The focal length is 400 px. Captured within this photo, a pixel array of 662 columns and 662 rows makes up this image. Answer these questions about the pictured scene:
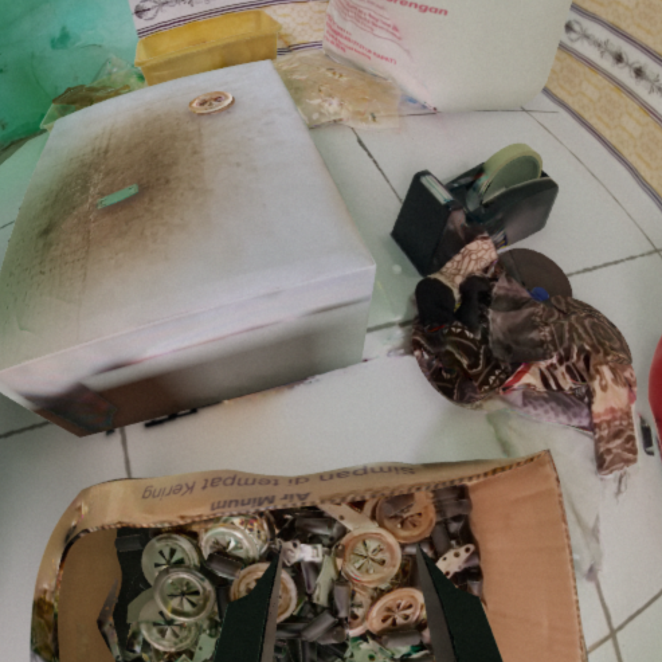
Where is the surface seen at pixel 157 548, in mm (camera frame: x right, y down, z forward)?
(-103, 128, 195)

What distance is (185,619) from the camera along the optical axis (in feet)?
0.573

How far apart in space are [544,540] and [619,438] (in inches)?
6.72

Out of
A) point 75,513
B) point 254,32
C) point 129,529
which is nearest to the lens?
point 75,513

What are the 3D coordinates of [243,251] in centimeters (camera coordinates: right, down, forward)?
(-4.6, -4.2, 20.3)

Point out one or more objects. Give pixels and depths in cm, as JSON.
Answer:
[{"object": "white rectangular block", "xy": [261, 231], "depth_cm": 21.1}, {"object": "black tape dispenser", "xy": [521, 214], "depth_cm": 32.5}, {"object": "slotted disc", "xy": [351, 539], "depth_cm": 20.7}]

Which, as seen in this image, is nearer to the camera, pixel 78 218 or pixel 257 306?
pixel 257 306

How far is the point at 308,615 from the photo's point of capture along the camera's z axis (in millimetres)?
192

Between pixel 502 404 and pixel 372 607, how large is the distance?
0.168 meters

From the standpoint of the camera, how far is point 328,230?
0.211 m

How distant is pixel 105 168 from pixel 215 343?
172 mm

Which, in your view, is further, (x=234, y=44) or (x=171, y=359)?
(x=234, y=44)

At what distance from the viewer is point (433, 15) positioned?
1.156 ft

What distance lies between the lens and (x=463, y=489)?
234 millimetres

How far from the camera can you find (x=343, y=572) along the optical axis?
0.648 ft

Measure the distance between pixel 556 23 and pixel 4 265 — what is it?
0.679m

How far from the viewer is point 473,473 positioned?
0.481 feet

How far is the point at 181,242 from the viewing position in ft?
0.681
